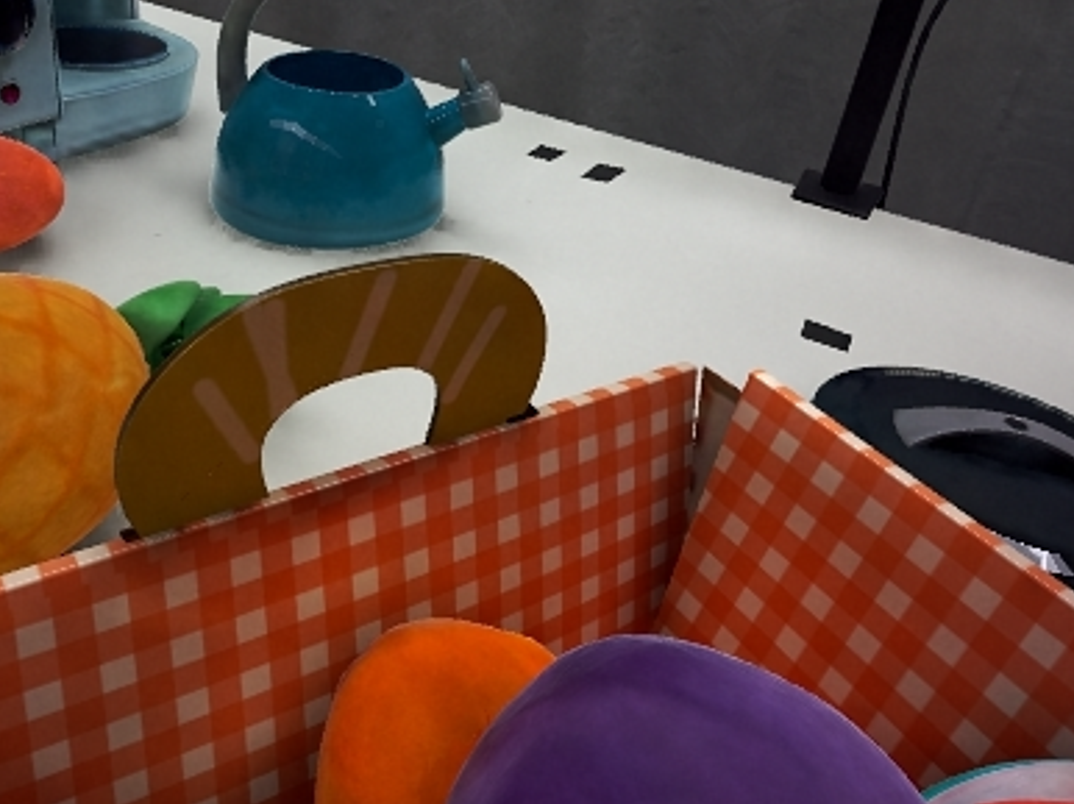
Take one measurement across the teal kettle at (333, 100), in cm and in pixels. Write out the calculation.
Physical size ≈ 14.3 cm
Edge pixels: (217, 93), (500, 110)
Size in the image = sqrt((500 - 217)^2 + (110 - 93)^2) = 284 px
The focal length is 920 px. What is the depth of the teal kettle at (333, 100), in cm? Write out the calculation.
Distance = focal length * physical size / size in the image = 920 * 14.3 / 284 = 46.3 cm
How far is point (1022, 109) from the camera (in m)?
0.839
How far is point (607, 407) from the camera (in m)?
0.189
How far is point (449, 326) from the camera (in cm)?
15.8
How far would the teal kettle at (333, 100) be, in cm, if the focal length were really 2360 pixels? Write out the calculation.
Distance = focal length * physical size / size in the image = 2360 * 14.3 / 284 = 118.8 cm
